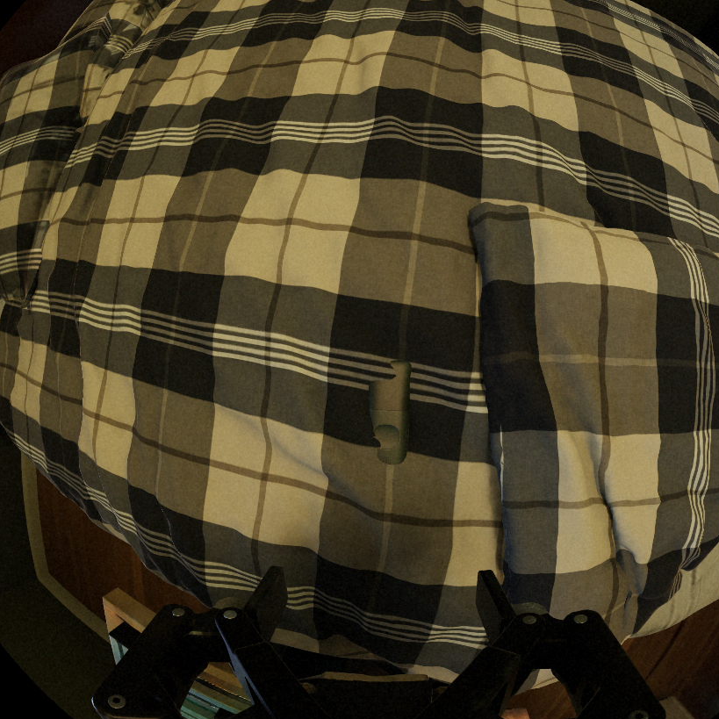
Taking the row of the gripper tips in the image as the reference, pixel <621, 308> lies above it.
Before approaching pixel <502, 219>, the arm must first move 0.126 metres to the right and 0.263 metres up.
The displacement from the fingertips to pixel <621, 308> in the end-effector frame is 0.242 metres to the right, 0.160 metres up and 0.147 metres forward.
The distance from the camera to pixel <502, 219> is 0.347 metres.
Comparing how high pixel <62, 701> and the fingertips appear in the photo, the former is lower.
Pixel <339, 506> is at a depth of 0.342 metres.
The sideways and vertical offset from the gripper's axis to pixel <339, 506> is 0.053 metres to the left and 0.050 metres down.
